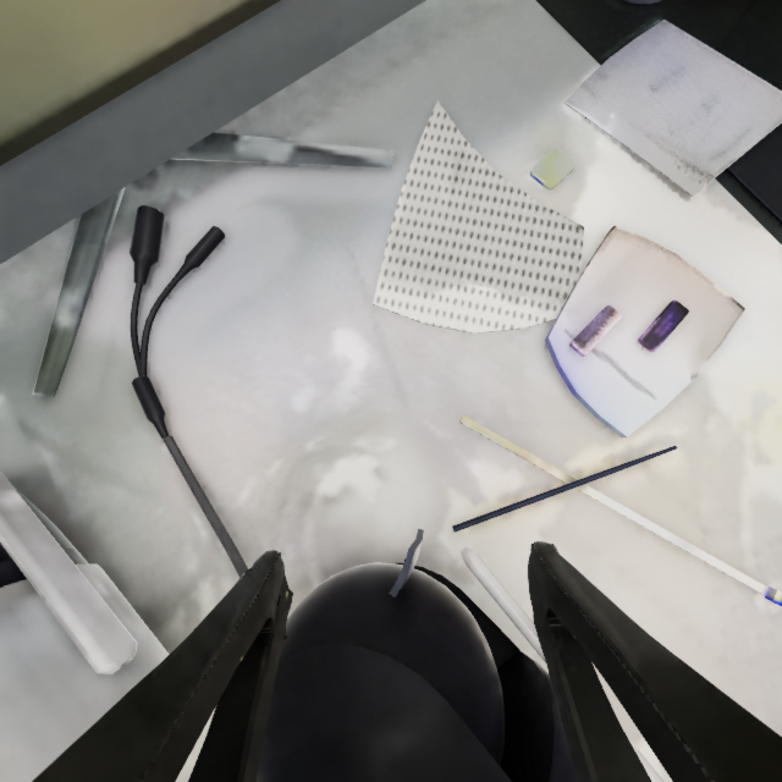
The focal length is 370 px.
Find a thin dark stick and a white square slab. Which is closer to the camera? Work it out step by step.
Thin dark stick: at (562, 490), depth ≈ 22.4 cm
White square slab: at (664, 103), depth ≈ 27.8 cm
Depths: 22.4 < 27.8
Answer: thin dark stick
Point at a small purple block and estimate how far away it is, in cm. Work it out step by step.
Location: (583, 342)
Opposite edges: (575, 351), (616, 310)
Apparent size = √((616 - 575)² + (351 - 310)²) = 58 px
Real size ≈ 4.0 cm
Distance = focal length × real size / apparent size = 370 × 4.0 / 58 = 25.5 cm
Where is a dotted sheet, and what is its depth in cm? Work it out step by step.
Location: (445, 216)
Opposite edges: (398, 201), (580, 268)
Apparent size = √((580 - 398)² + (268 - 201)²) = 194 px
Real size ≈ 13.8 cm
Distance = focal length × real size / apparent size = 370 × 13.8 / 194 = 26.3 cm
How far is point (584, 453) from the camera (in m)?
0.233
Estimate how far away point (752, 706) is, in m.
0.205
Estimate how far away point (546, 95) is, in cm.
28.6
